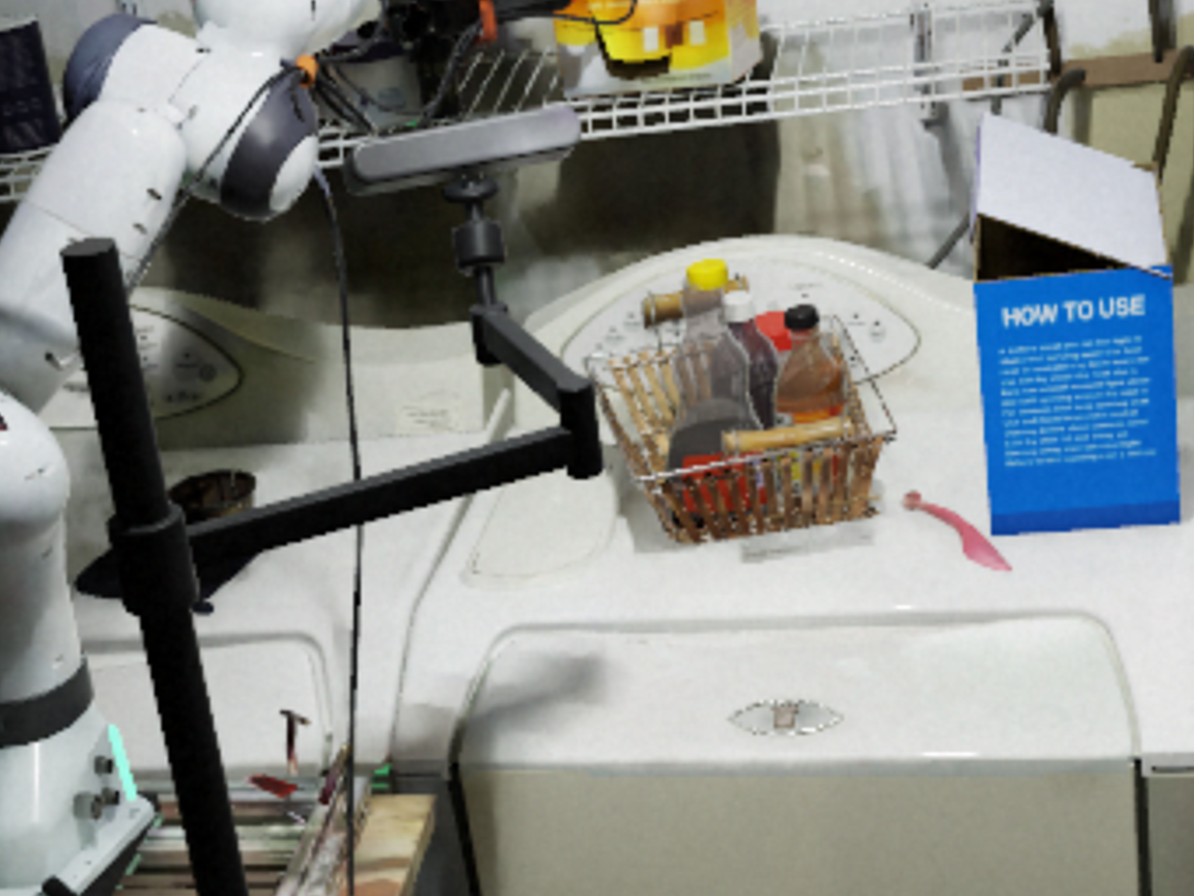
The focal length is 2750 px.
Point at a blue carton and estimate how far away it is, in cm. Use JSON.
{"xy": [1066, 267], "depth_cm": 257.3}
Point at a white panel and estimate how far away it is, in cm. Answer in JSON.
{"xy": [681, 841], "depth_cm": 234.8}
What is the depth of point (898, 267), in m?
2.724
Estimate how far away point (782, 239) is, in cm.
274.7
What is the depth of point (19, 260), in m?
2.101
